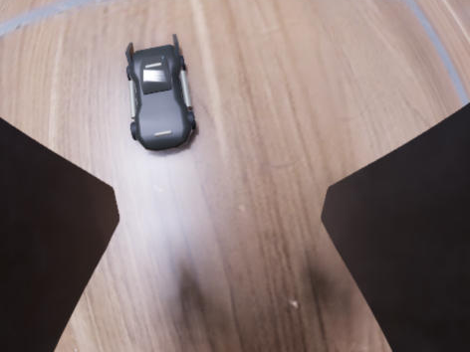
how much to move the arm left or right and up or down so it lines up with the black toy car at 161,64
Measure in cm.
3.2 cm to the left and 3.4 cm up

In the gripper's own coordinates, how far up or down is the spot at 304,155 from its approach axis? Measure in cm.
1.7 cm down

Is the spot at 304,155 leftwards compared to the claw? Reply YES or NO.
NO

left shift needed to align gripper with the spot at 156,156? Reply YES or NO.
YES

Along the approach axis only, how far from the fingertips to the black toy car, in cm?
8.7 cm

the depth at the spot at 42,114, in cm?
14.8 cm

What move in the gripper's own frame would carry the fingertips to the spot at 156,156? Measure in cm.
3.4 cm to the left, 1.6 cm down and 7.1 cm forward

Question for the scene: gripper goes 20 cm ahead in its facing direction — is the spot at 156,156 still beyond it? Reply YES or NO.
NO

